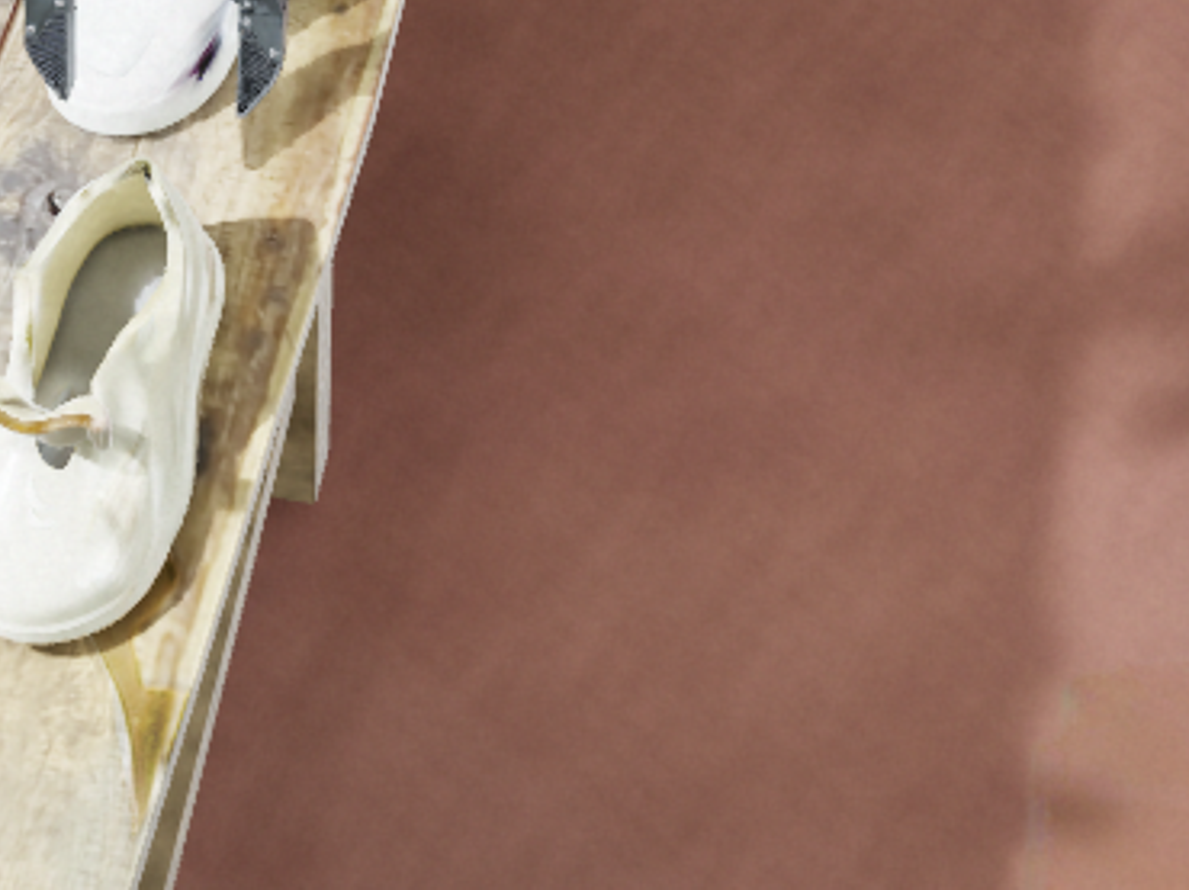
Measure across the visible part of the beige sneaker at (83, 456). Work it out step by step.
Real size ≈ 27.6 cm
Edges: (53, 641), (134, 157)
Size in pixels = √((134 - 53)² + (641 - 157)²) = 491 px
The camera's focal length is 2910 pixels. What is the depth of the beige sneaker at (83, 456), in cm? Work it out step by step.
Distance = focal length × real size / size in pixels = 2910 × 27.6 / 491 = 163.6 cm
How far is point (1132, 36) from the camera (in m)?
3.13
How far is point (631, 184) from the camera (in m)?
2.92
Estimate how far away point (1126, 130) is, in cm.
305.0
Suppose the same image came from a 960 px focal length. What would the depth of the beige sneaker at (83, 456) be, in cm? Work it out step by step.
Distance = focal length × real size / size in pixels = 960 × 27.6 / 491 = 54.0 cm
